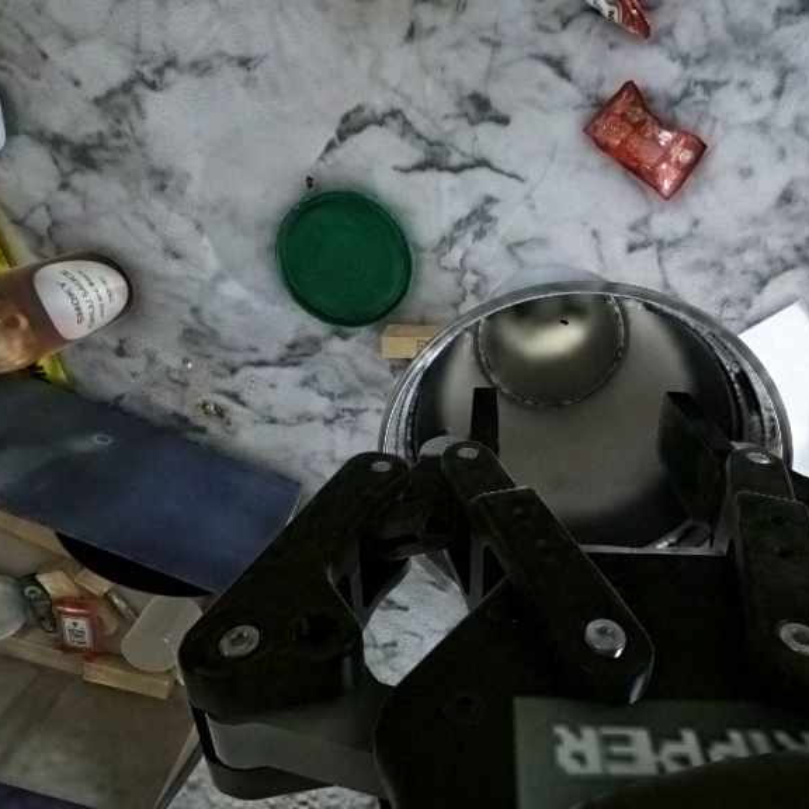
[INFO] lateral gap from the gripper to the red sachet located at (629,148): 0.054 m right
[INFO] fingertip move to the green lid located at (344,245): 0.115 m left, 0.019 m up and 0.206 m forward
[INFO] the red sachet located at (629,148) forward separation from fingertips along the approach axis: 0.196 m
[INFO] remaining fingertip advance to the sauce bottle located at (103,291): 0.180 m
[INFO] hand lateral shift for the sauce bottle located at (103,291): 0.258 m left
